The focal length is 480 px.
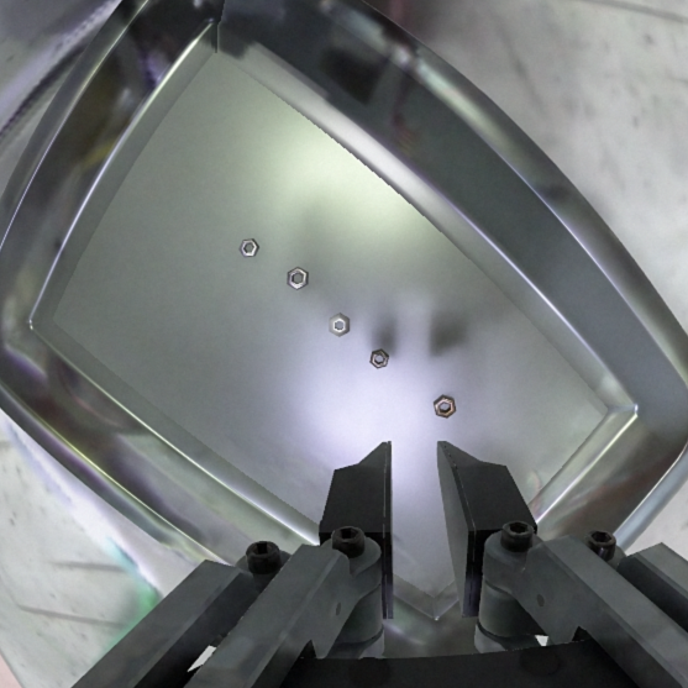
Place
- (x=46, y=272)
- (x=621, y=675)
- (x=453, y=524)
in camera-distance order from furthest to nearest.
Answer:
(x=46, y=272) → (x=453, y=524) → (x=621, y=675)

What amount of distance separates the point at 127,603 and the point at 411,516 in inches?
7.07

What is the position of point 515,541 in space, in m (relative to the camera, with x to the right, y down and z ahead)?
(0.026, 0.029, 0.064)

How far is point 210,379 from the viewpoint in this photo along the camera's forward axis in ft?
0.645

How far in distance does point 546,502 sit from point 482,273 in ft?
0.348

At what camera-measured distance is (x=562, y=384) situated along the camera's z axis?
18.3 cm

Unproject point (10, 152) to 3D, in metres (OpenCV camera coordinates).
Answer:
(-0.169, -0.104, 0.191)

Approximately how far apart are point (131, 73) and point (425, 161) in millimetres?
128

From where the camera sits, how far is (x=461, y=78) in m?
0.144

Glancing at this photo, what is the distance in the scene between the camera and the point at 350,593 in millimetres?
61

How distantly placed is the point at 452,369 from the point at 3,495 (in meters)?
0.266

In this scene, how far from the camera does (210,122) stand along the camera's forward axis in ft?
0.585

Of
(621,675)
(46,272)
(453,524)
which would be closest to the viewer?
(621,675)

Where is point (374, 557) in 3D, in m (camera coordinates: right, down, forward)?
(0.004, 0.032, 0.066)

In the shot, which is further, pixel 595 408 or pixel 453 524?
pixel 595 408

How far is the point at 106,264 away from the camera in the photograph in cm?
19.3

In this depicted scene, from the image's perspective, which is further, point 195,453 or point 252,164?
point 195,453

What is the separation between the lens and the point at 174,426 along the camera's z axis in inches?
7.99

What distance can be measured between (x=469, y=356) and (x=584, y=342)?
50 mm

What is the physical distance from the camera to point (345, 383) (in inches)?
7.53

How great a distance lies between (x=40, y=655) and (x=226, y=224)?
34.1 centimetres

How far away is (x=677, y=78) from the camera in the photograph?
15.6 centimetres

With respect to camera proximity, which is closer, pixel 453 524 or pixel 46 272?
pixel 453 524
